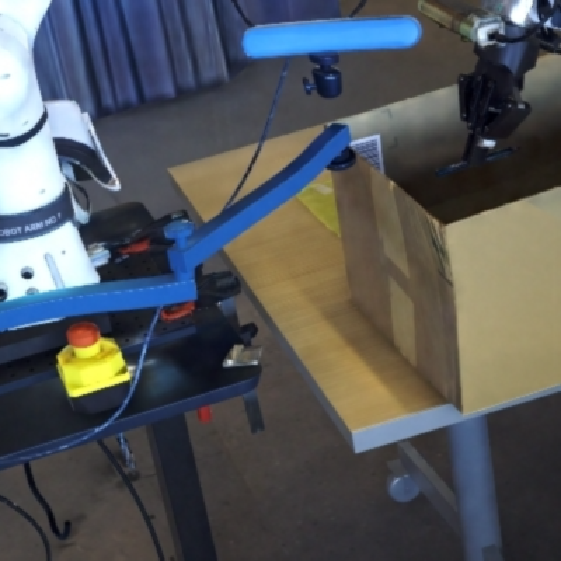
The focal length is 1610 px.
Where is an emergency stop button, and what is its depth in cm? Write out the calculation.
Position in the image: (96, 362)
Opposite edges: (76, 324), (106, 409)
Span in pixels = sqrt((106 - 76)^2 + (409 - 324)^2) = 90 px
Physical span ≈ 11.0 cm
Distance from the camera = focal length * physical span / span in pixels = 1610 * 11.0 / 90 = 196.8 cm
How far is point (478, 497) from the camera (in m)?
2.533
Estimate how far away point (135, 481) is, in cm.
322.3
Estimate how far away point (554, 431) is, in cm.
307.5
